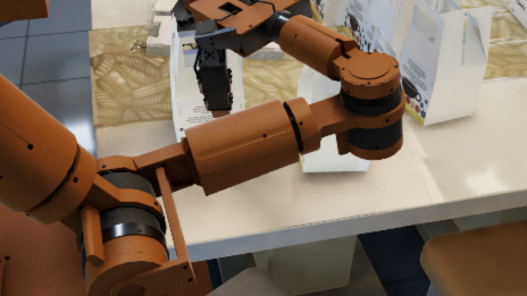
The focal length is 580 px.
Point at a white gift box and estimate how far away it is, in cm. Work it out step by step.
Pixel: (446, 64)
Endpoints: (401, 48), (487, 61)
Apparent size = sqrt((487 - 401)**2 + (61 - 48)**2) = 87 px
Actual size ~ 13.7 cm
Depth = focal length * actual size / apparent size = 580 * 13.7 / 87 = 91.3 cm
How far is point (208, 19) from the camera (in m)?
0.764
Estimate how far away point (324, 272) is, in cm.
145.1
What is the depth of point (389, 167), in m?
0.900
